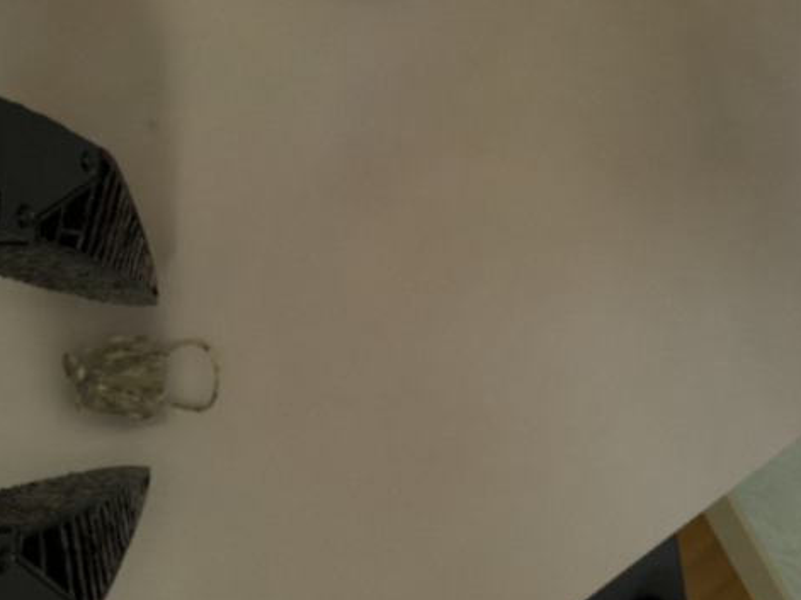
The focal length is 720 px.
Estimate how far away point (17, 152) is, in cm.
12.5
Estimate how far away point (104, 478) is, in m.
0.174
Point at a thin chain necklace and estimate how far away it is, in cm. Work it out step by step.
Location: (133, 398)
Edge pixels: (71, 381), (221, 371)
Size in pixels = √((221 - 71)² + (381 - 371)²) = 150 px
True size ≈ 4.2 cm
Distance = focal length · true size / size in pixels = 720 · 4.2 / 150 = 20.2 cm
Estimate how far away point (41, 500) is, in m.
0.148
